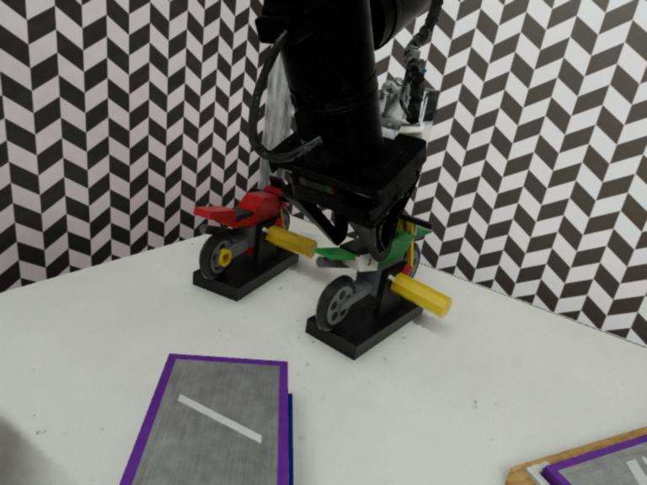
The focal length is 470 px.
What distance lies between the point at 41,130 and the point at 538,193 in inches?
20.85

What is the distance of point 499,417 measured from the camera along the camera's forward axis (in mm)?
347

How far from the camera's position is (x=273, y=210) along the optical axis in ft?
1.644

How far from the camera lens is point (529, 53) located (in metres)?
0.511

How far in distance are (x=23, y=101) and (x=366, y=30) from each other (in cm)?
34.6

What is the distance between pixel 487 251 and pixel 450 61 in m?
0.236

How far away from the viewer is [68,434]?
0.279 metres

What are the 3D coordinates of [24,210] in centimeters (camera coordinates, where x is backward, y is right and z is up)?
(-46.3, -29.7, 3.1)

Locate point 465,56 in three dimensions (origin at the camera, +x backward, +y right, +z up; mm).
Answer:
(-548, 167, 218)

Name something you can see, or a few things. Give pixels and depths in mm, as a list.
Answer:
- yellow octagonal cylinder [404, 284]: 415 mm
- dirt bike [407, 231]: 443 mm
- toy motorcycle [219, 241]: 435 mm

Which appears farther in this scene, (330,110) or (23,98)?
(23,98)

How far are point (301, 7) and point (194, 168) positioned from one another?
42.1cm

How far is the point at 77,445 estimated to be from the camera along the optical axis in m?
0.273

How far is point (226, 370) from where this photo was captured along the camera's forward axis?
26.8 centimetres

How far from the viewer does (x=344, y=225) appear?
407 millimetres

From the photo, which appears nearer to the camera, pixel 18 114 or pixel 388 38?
pixel 388 38

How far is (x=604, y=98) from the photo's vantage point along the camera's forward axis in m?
0.482

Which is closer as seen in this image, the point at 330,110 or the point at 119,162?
the point at 330,110
